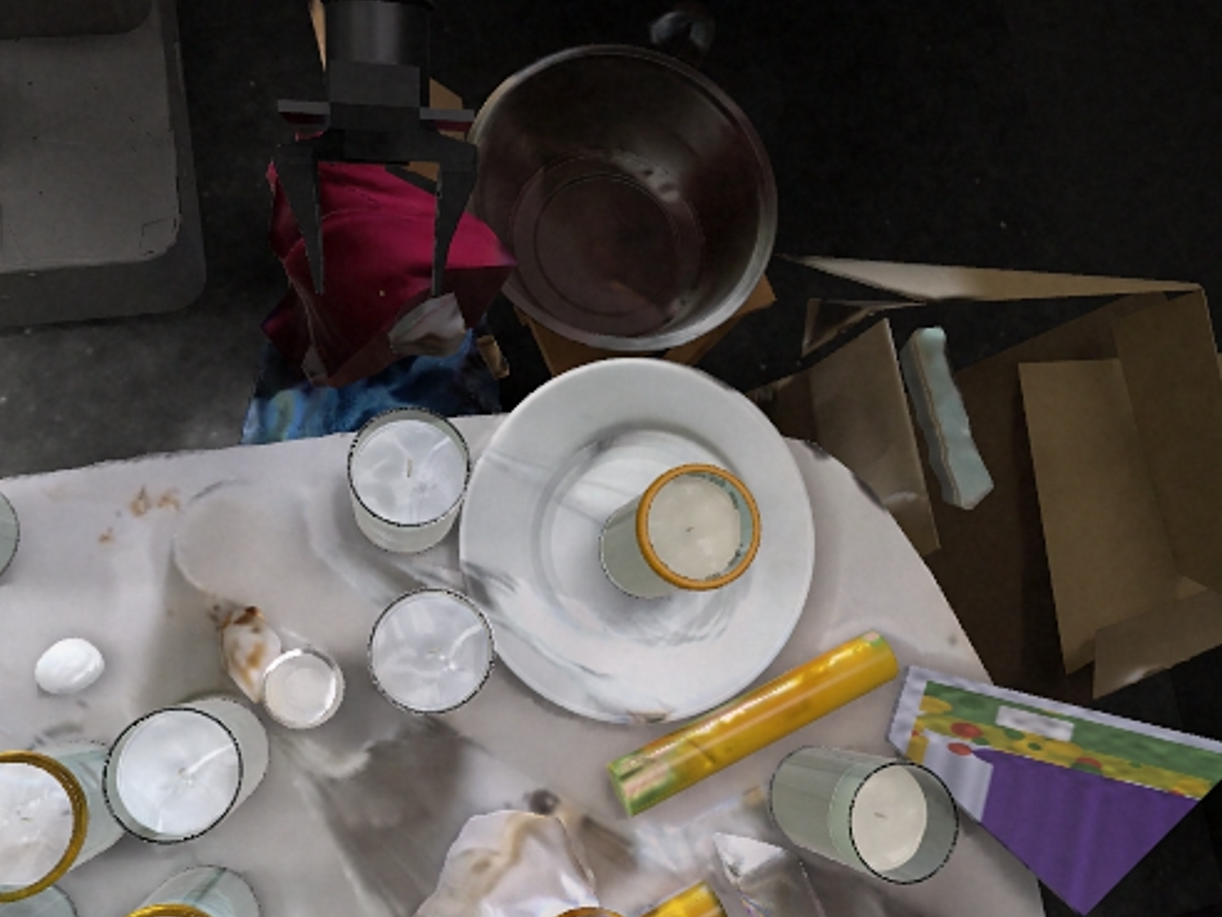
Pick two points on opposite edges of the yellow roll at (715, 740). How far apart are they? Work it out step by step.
Actual size ≈ 21.6 cm
Opposite edges: (616, 793), (891, 648)
Size in the image = √((891 - 616)² + (793 - 648)²) = 311 px
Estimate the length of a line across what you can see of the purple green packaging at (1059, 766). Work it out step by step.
Actual size ≈ 12.2 cm
Opposite edges: (1033, 874), (1075, 706)
Size in the image = √((1075 - 1033)² + (874 - 706)²) = 173 px
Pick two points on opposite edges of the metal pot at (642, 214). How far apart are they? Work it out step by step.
Actual size ≈ 31.1 cm
Opposite edges: (620, 45), (620, 352)
Size in the image = 352 - 45 = 307 px
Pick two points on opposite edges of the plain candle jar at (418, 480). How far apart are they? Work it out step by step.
Actual size ≈ 7.0 cm
Opposite edges: (348, 480), (468, 480)
Size in the image = 468 - 348 = 120 px
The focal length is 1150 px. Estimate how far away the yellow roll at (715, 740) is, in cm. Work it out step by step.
Depth = focal length × actual size / size in the image = 1150 × 21.6 / 311 = 79.9 cm
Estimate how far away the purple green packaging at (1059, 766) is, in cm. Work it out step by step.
Depth = focal length × actual size / size in the image = 1150 × 12.2 / 173 = 81.1 cm
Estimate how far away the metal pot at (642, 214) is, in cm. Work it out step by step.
Depth = focal length × actual size / size in the image = 1150 × 31.1 / 307 = 116.5 cm
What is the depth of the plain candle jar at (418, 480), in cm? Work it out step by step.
Depth = focal length × actual size / size in the image = 1150 × 7.0 / 120 = 67.1 cm
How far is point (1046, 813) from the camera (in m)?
0.801
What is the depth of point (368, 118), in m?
0.554
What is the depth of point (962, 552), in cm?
155.6
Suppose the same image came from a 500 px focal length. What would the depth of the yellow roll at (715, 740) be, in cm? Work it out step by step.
Depth = focal length × actual size / size in the image = 500 × 21.6 / 311 = 34.7 cm
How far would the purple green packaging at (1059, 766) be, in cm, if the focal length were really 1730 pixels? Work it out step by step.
Depth = focal length × actual size / size in the image = 1730 × 12.2 / 173 = 122.0 cm
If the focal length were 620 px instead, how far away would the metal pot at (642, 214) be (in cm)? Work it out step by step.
Depth = focal length × actual size / size in the image = 620 × 31.1 / 307 = 62.8 cm
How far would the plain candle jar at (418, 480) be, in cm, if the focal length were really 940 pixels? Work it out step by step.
Depth = focal length × actual size / size in the image = 940 × 7.0 / 120 = 54.8 cm
